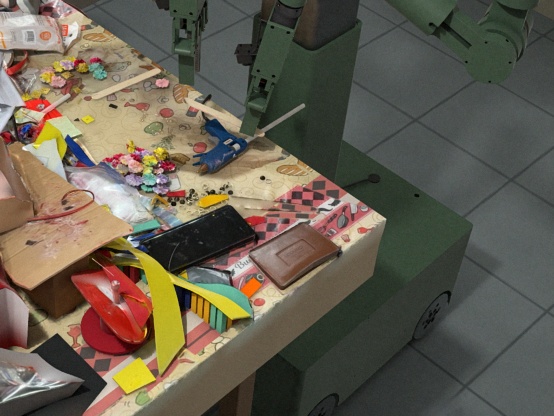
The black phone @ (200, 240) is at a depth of 1.52 meters.
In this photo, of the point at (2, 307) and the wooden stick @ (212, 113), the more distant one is the wooden stick @ (212, 113).
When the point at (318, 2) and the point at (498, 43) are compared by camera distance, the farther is the point at (318, 2).
